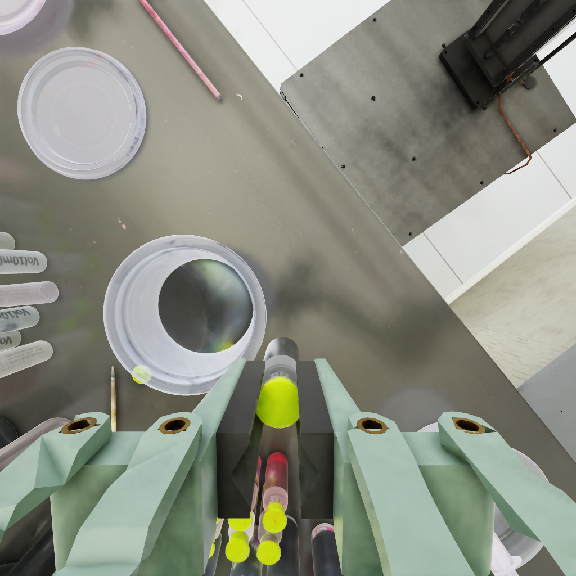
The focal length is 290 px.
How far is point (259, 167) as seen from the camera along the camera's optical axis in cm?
23.3

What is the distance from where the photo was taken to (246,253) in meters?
0.238

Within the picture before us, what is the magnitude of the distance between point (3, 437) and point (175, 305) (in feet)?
0.600

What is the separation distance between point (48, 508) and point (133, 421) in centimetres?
11.3

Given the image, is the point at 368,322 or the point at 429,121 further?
the point at 429,121

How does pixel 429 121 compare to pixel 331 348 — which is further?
pixel 429 121

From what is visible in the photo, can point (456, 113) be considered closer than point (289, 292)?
No

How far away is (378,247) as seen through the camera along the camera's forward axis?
0.779ft

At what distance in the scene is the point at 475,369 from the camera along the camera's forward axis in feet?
0.803

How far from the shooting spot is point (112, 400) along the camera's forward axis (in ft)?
0.797

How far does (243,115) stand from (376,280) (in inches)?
6.79

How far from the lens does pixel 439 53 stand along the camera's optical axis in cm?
73.2

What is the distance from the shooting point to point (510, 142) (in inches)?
29.44

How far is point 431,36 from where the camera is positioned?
72.9cm

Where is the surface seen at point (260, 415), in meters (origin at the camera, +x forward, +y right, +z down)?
(0.097, -0.009, 0.043)

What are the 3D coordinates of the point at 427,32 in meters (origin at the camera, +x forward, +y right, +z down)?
(0.728, 0.354, -0.651)

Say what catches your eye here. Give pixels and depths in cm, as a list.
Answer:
- translucent lid (95,118): 22.9 cm

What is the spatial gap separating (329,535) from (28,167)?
39.4 centimetres
